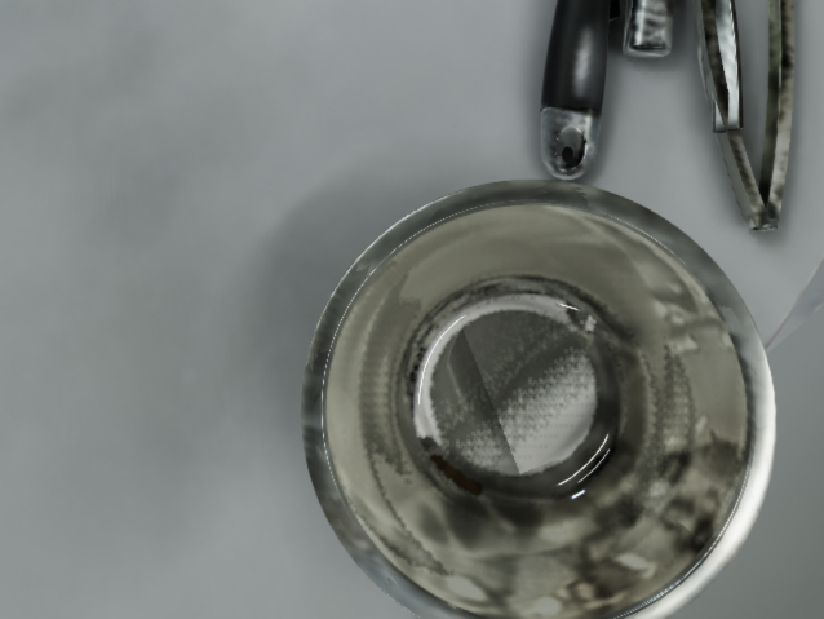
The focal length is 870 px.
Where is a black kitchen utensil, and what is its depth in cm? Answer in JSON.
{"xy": [584, 56], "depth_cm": 43.2}
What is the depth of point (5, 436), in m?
0.475
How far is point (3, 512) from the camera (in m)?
0.472
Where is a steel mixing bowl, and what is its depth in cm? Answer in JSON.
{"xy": [610, 419], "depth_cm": 43.9}
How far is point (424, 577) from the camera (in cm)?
37.9
